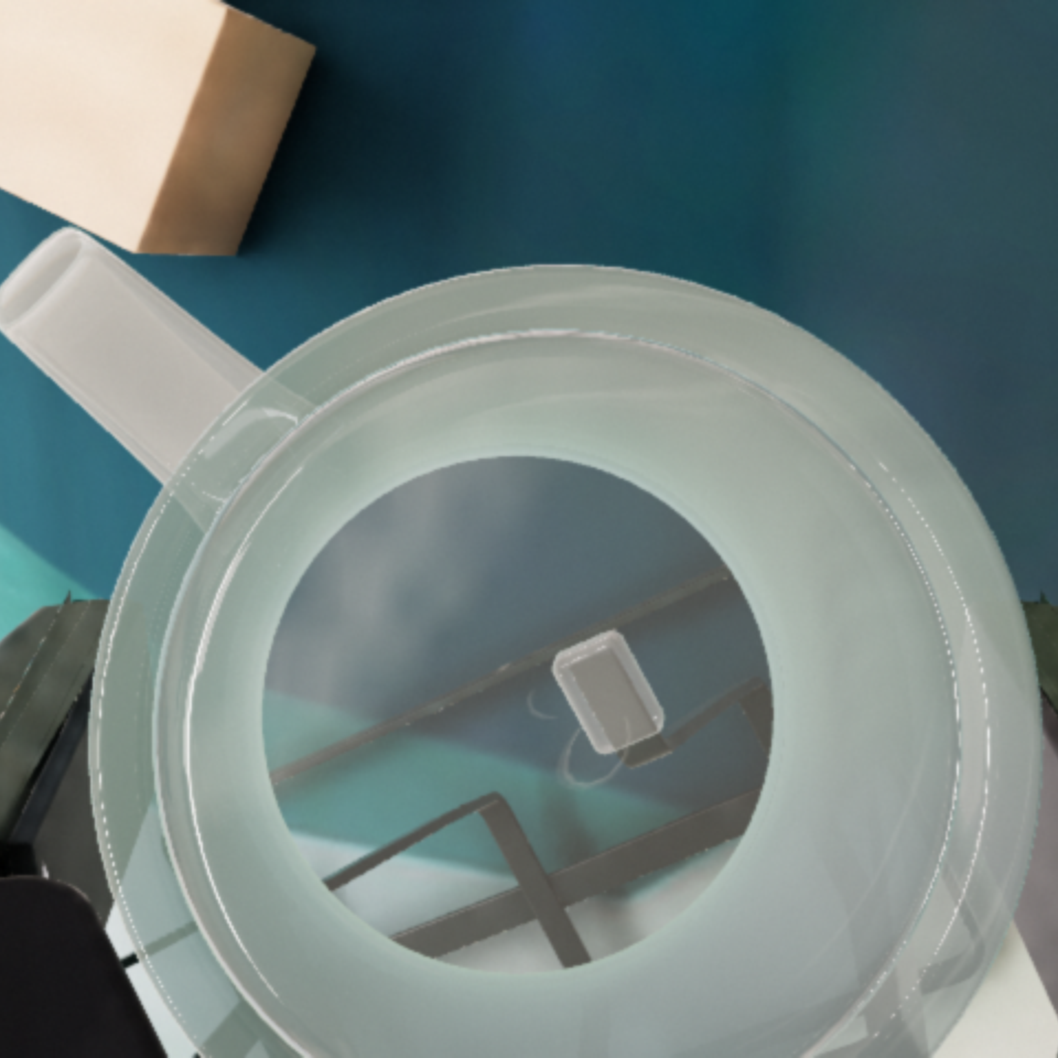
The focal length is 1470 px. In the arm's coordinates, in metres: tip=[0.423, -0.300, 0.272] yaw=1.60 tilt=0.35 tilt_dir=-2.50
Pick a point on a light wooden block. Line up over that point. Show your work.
Light wooden block: at (106, 104)
Spot straight below the gripper: (720, 406)
Offset right in the image ≈ -0.137 m
Offset up in the image ≈ 0.072 m
Image right, in the arm's axes = (cos(yaw), sin(yaw)) = (cos(1.60), sin(1.60)) = (-0.029, 1.000)
Image up, in the arm's axes = (-sin(yaw), cos(yaw)) = (-1.000, -0.029)
Move = offset right × image right + offset up × image up = -0.137 × (-0.029, 1.000) + 0.072 × (-1.000, -0.029) = (-0.068, -0.139) m
New position = tip + move = (0.423, -0.300) + (-0.068, -0.139) = (0.355, -0.439) m
Length of the move = √((-0.068)² + (-0.139)²) = 0.155 m
Lined up already (within 0.02 m)? 0.155 ≥ 0.02, so no
